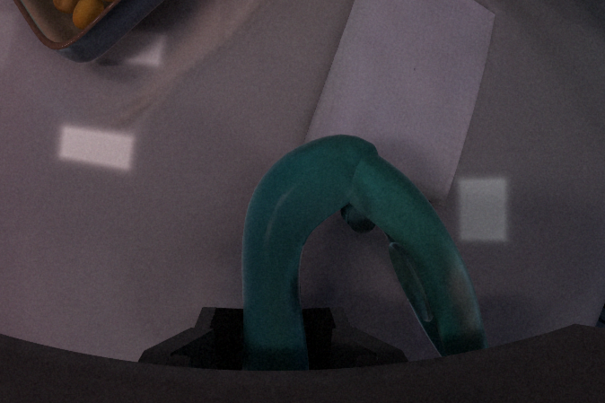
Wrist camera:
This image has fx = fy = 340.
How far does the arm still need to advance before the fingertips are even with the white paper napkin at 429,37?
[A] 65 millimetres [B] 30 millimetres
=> [A] 65 millimetres
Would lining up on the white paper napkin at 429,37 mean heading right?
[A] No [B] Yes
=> [B] Yes
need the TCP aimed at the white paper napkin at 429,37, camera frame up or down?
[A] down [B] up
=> [B] up
